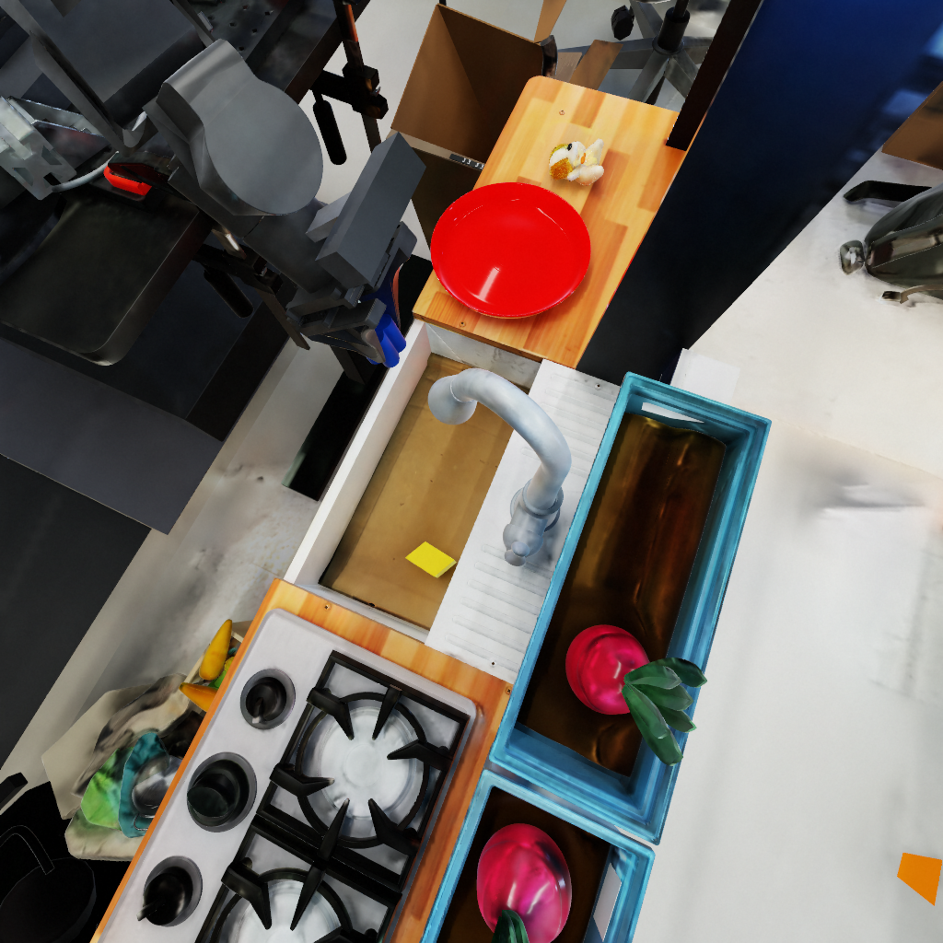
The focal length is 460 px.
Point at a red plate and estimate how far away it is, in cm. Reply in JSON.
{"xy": [528, 260], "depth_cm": 53.5}
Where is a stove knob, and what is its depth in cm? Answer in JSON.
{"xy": [270, 704], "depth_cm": 39.7}
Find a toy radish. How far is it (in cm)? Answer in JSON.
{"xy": [598, 678], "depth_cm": 27.2}
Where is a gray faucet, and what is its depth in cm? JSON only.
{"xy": [459, 397], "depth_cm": 30.2}
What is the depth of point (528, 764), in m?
0.26
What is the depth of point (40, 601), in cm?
100.2
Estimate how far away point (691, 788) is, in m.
0.89
